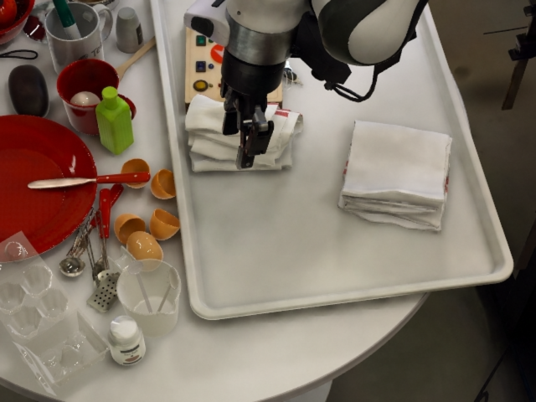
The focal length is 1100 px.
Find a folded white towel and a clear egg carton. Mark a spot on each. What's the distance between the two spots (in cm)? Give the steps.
Folded white towel: at (378, 172), depth ≈ 161.5 cm
Clear egg carton: at (42, 293), depth ≈ 148.3 cm
Offset in the image plane ≈ 49.5 cm
Depth offset = 161.5 − 148.3 = 13.2 cm
Distance = √(offset in the image plane² + depth offset²) = √(49.5² + 13.2²) = 51.2 cm
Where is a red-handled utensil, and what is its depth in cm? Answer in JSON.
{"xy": [106, 193], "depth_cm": 159.3}
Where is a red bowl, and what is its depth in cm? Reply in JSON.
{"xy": [5, 35], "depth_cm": 173.4}
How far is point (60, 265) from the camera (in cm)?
153.1
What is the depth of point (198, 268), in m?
1.53
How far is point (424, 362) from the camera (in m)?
2.28
